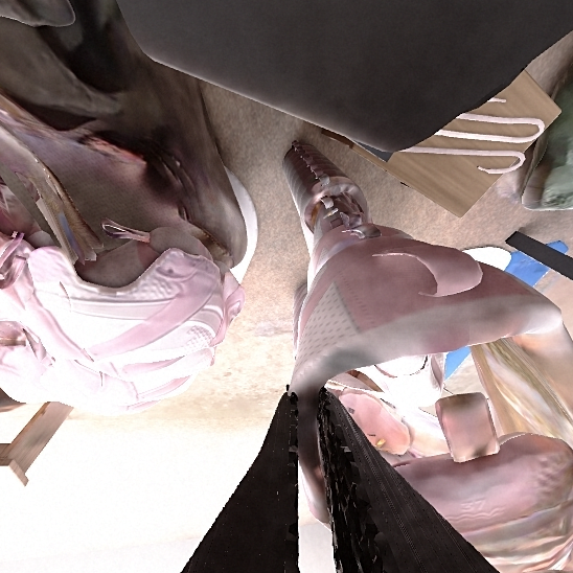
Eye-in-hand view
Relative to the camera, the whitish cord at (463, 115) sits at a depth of 29 cm.
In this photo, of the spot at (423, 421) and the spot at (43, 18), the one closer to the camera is the spot at (43, 18).
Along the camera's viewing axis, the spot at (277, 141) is 47 cm out.
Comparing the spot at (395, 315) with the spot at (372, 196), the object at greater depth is the spot at (372, 196).
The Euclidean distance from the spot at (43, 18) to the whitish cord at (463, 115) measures 45 cm.
